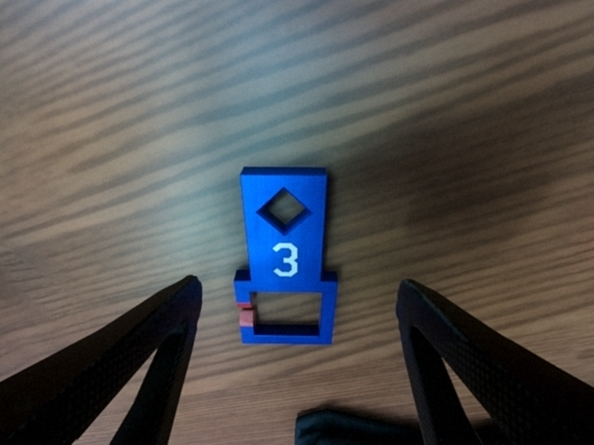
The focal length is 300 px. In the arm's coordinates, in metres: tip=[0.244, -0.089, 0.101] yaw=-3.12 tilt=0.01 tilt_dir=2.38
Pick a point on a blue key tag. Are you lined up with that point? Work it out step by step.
Blue key tag: at (298, 252)
Where the gripper would land: (298, 253)
Error right in the picture ≈ 0.000 m
Error up in the picture ≈ 0.001 m
Picture right, in the arm's axes = (cos(yaw), sin(yaw)) = (cos(-3.12), sin(-3.12)) = (-1.000, -0.022)
Picture up, in the arm's axes = (-sin(yaw), cos(yaw)) = (0.022, -1.000)
Move = error right × picture right + error up × picture up = 0.000 × (-1.000, -0.022) + 0.001 × (0.022, -1.000) = (0.000, -0.001) m
Goal = tip + move = (0.244, -0.089) + (0.000, -0.001) = (0.244, -0.090) m
Distance to move = √(0.000² + (-0.001)²) = 0.001 m
Lined up (within 0.02 m)? 0.001 < 0.02, so yes
